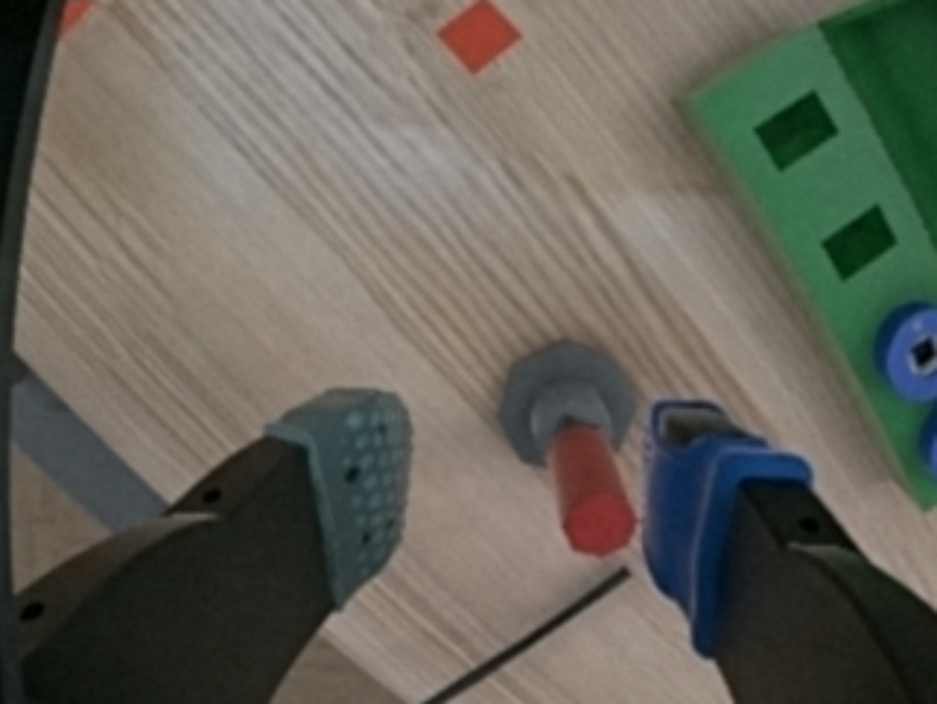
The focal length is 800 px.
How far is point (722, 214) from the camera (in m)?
0.26
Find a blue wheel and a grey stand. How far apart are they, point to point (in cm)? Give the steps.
Blue wheel: at (920, 343), depth: about 24.8 cm
Grey stand: at (567, 389), depth: about 25.8 cm
Difference across the image: about 12.1 cm
Depth difference = 25.8 - 24.8 = 1.0 cm
Distance = sqrt(difference across the image^2 + depth difference^2) = sqrt(12.1^2 + 1.0^2) = 12.1 cm
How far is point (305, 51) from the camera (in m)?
0.22
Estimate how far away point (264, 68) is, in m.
0.22
